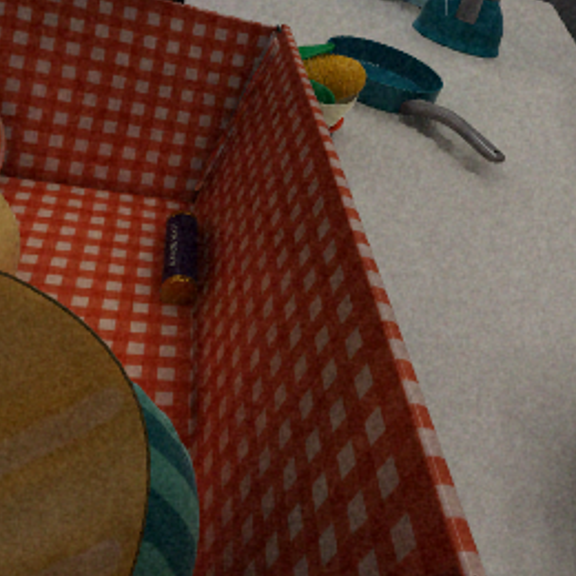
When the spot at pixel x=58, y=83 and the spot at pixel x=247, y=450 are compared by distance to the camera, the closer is the spot at pixel x=247, y=450.
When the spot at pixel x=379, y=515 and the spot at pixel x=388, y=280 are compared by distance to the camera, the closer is the spot at pixel x=379, y=515.
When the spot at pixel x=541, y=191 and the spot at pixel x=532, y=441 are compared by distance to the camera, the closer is the spot at pixel x=532, y=441.
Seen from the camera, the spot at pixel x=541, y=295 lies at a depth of 34.5 cm.
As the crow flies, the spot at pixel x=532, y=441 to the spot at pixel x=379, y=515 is 16.7 cm.
